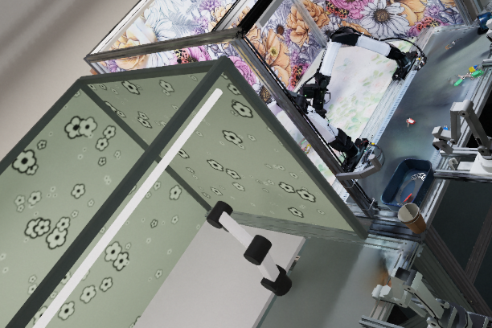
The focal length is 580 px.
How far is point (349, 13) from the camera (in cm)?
336.1
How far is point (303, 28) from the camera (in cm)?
355.8
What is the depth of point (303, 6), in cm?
350.8
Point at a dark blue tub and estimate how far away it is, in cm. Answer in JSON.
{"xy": [388, 195], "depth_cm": 236.4}
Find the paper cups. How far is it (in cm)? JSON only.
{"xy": [408, 216], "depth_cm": 220.7}
